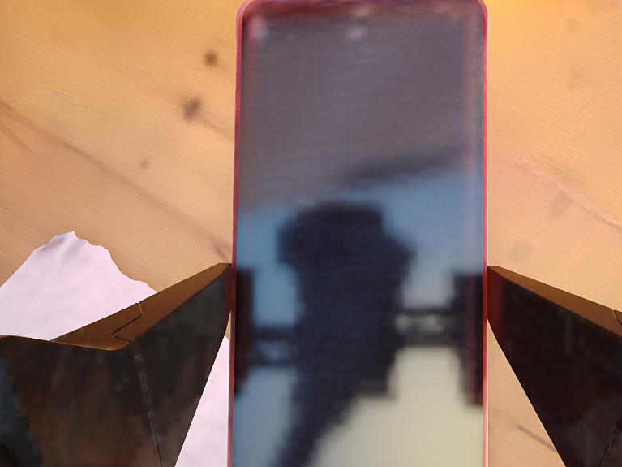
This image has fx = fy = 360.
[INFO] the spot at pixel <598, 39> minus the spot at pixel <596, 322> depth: 12.1 centimeters
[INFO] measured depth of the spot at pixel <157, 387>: 7.0 centimeters
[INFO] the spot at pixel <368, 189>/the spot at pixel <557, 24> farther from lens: the spot at pixel <557, 24>
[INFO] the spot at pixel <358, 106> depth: 10.8 centimeters
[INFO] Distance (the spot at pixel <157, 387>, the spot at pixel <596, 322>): 8.6 centimeters
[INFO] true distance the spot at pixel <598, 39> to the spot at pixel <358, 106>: 17.3 centimeters
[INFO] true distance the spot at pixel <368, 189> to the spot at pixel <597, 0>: 19.2 centimeters
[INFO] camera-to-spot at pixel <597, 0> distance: 19.0 centimeters
